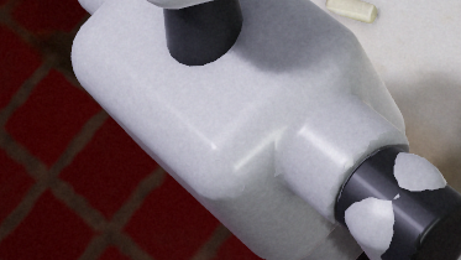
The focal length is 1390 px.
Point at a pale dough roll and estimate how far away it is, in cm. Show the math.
Location: (356, 9)
Opposite edges: (326, 0), (376, 15)
Size in pixels = √((376 − 326)² + (15 − 0)²) = 52 px
Real size ≈ 6.8 cm
Distance from the camera = focal length × real size ÷ size in pixels = 1390 × 6.8 ÷ 52 = 181.8 cm
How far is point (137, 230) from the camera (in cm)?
270.5
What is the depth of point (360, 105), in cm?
120.6
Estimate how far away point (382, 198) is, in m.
1.14
